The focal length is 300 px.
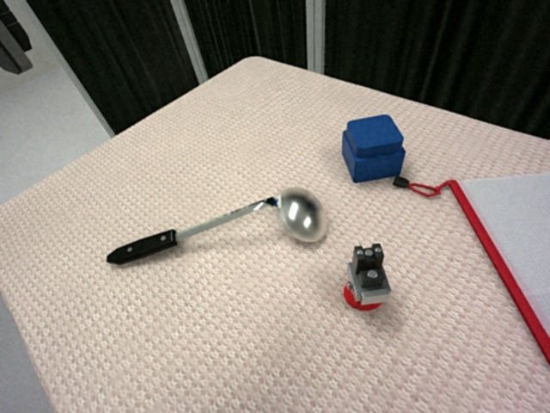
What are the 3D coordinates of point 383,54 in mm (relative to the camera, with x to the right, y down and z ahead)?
(227, -317, 628)

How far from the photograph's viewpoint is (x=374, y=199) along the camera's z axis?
1.164ft

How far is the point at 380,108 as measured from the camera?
0.464 metres

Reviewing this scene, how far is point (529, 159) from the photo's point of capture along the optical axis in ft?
1.182

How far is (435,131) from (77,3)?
1.228m

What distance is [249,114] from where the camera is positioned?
502 millimetres

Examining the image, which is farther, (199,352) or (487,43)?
(487,43)

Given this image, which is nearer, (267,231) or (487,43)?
(267,231)

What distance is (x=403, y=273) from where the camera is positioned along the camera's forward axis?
0.292 m

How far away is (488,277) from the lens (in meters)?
0.278

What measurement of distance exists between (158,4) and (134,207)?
3.068 ft

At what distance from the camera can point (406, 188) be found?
1.171 ft

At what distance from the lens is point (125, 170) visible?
45.3cm

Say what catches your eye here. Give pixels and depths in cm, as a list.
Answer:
- silver ladle (294, 208): 32.0 cm
- small blue box (370, 151): 33.9 cm

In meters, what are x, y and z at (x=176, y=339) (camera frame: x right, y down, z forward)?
(-0.092, 0.124, 0.282)

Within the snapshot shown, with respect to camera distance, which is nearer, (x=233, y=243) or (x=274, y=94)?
(x=233, y=243)

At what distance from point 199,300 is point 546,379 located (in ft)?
0.956

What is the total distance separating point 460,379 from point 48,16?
58.86 inches
